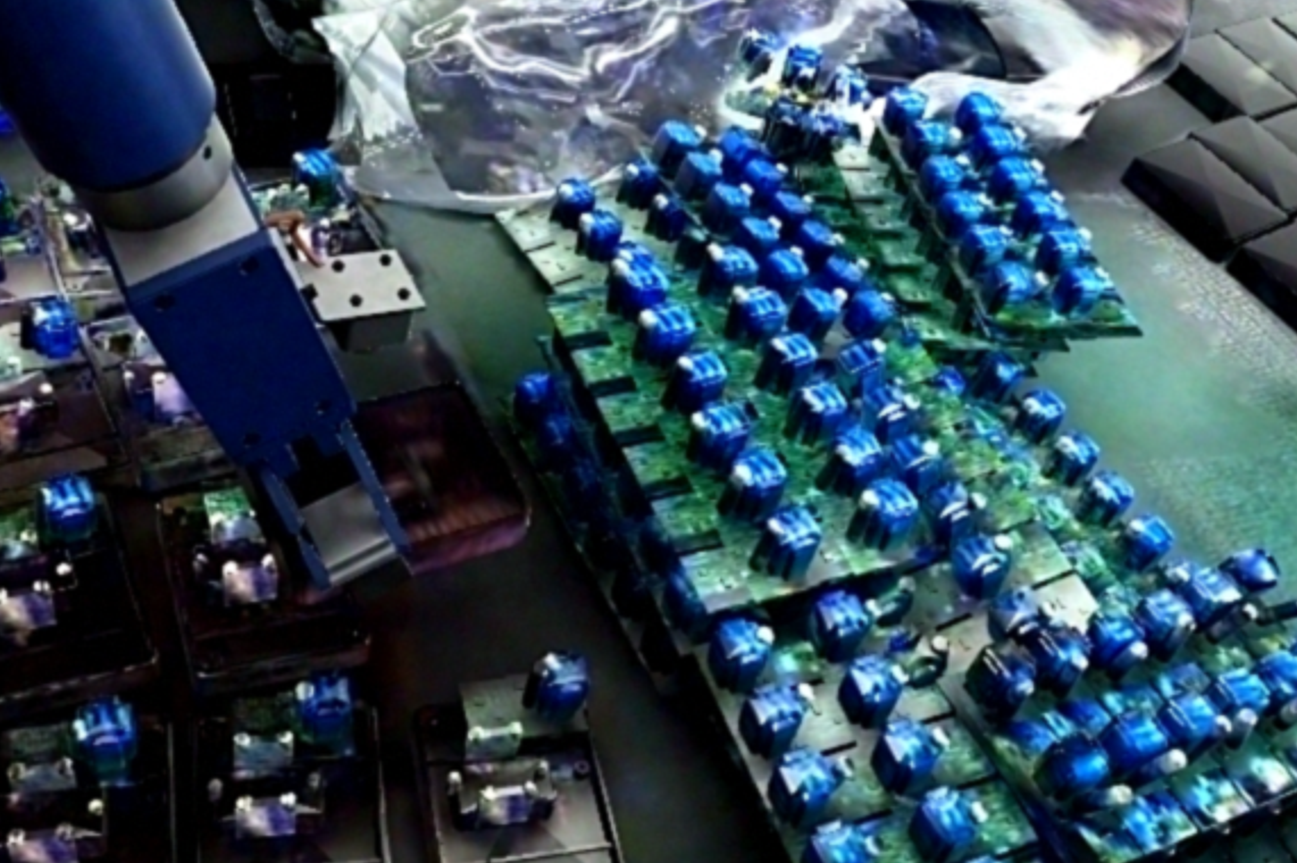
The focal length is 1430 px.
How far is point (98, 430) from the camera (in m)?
0.65
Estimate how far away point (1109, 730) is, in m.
0.55
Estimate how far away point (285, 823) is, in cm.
53.9
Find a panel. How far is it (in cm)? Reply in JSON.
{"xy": [1150, 768], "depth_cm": 54.3}
